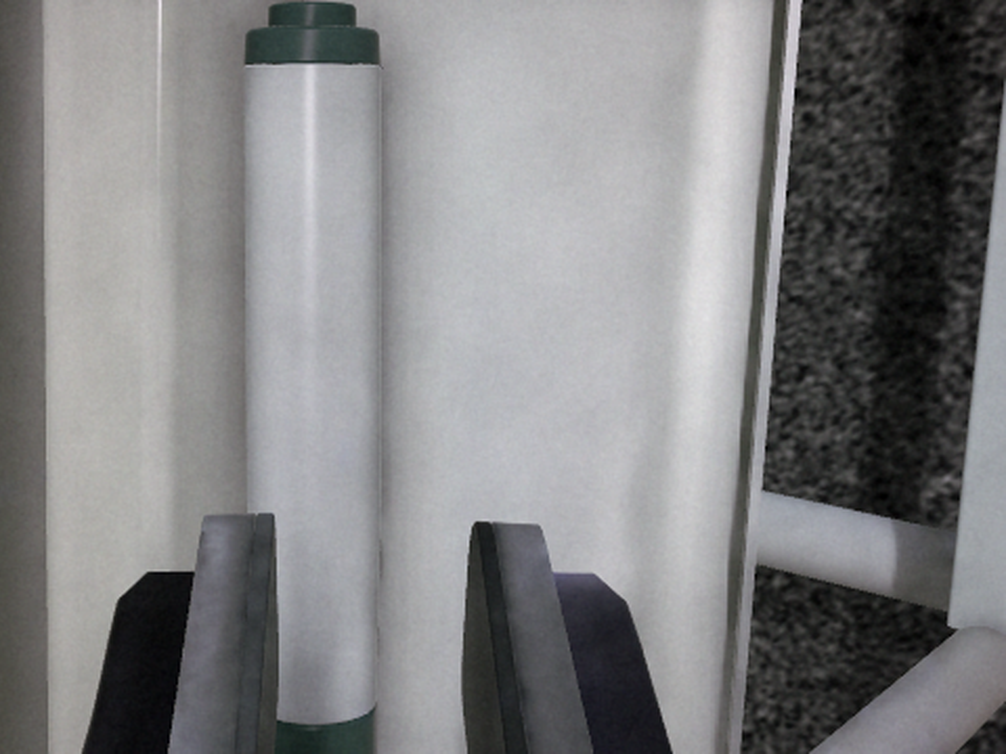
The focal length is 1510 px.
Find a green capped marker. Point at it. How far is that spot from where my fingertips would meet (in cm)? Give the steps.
Where the fingertips would meet: at (369, 598), depth: about 14.4 cm
Green capped marker: at (309, 80), depth: about 18.8 cm
Forward = object depth - fingertip depth = 18.8 - 14.4 = 4.4 cm
Right of the fingertips: about -0.7 cm
Down from the fingertips: about -5.8 cm
Straight-line distance = sqrt(forward^2 + right^2 + down^2) = sqrt(4.4^2 + (-0.7)^2 + (-5.8)^2) = 7.3 cm
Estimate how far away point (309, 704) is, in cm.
20.3
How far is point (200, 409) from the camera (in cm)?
20.3
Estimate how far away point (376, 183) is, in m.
0.196
